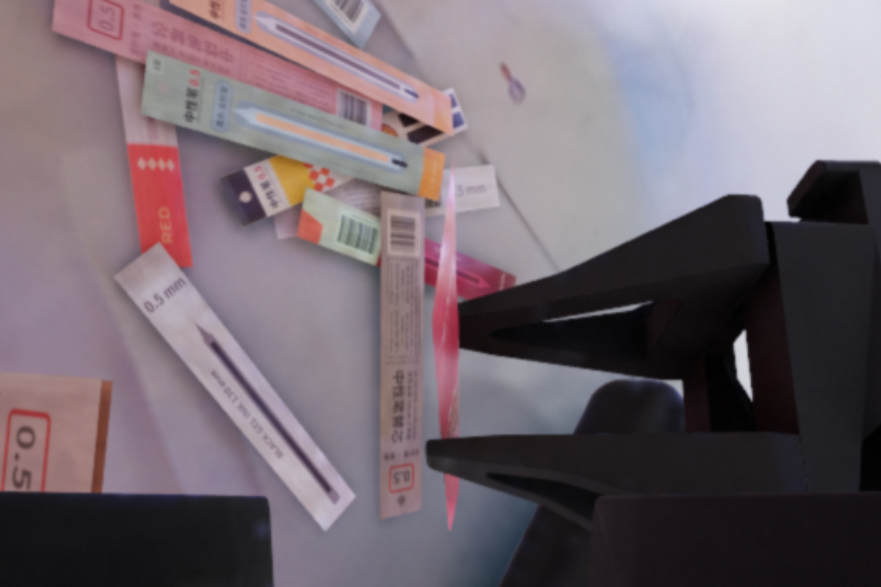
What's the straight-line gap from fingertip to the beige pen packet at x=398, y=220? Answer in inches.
Around 14.0 inches, I'd say.
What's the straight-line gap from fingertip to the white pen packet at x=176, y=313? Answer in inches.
Around 11.5 inches, I'd say.
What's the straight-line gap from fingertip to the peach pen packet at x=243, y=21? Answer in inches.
Around 13.9 inches, I'd say.
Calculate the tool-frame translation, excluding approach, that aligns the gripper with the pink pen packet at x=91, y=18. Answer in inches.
It's 5.7 inches to the left and 4.9 inches up.
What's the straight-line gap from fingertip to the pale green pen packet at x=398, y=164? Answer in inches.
Around 14.4 inches, I'd say.
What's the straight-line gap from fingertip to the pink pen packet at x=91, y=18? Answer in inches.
Around 12.9 inches, I'd say.
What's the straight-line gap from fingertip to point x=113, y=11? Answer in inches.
Around 13.1 inches, I'd say.
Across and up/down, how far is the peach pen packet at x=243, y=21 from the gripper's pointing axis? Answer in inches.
To line the gripper up with the peach pen packet at x=243, y=21 in its own frame, it should move 3.5 inches to the left and 5.3 inches up.
